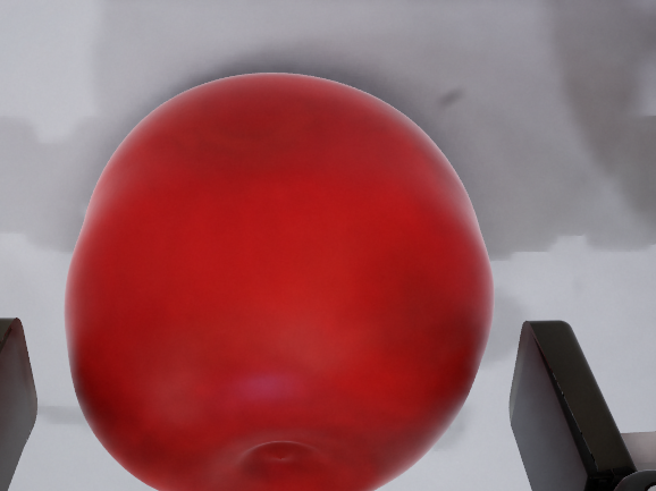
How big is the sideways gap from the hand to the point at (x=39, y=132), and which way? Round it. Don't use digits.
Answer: Left by four centimetres
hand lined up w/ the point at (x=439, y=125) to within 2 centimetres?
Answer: No
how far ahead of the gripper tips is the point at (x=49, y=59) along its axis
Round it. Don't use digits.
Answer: Two centimetres
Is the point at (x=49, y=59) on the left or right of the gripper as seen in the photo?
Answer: Left
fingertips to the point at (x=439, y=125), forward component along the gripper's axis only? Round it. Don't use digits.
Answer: Two centimetres
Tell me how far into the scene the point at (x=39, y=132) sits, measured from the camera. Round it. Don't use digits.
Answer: Seventeen centimetres
